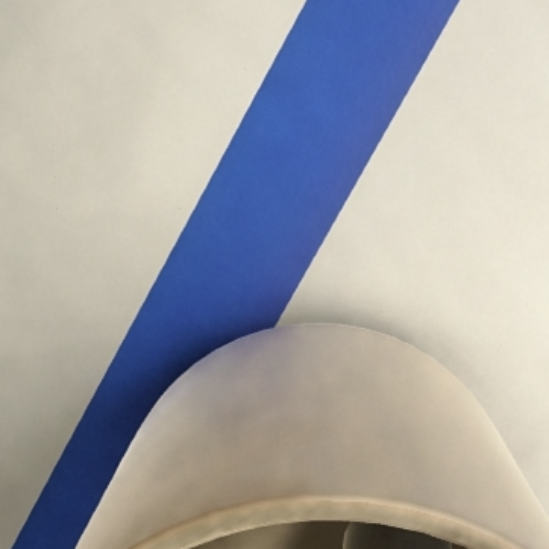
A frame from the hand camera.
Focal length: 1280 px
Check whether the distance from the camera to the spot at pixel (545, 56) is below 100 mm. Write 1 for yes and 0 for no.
0
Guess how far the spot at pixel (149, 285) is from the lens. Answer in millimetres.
245 mm.
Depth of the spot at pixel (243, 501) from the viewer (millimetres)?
143 mm.
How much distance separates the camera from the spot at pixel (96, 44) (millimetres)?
236 mm.
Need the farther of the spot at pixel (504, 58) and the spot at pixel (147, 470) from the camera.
The spot at pixel (504, 58).
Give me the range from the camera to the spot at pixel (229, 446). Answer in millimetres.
167 mm.
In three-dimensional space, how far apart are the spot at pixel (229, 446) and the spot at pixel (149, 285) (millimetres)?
82 mm.
